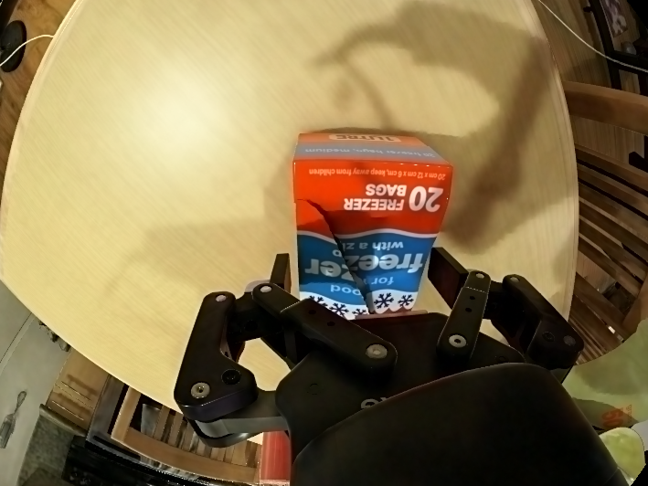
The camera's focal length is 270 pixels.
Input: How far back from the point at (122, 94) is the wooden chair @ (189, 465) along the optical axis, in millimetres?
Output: 377 mm
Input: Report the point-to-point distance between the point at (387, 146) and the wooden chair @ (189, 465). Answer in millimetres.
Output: 854 mm
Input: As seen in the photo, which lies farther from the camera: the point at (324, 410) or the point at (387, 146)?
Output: The point at (387, 146)
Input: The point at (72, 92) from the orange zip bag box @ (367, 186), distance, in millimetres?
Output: 226 mm
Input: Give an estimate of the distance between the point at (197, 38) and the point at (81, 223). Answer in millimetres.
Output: 196 mm
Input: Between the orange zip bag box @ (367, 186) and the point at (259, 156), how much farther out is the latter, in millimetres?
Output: 44 mm
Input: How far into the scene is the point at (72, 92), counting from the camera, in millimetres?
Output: 120 mm
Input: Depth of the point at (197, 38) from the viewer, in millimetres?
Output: 119 mm
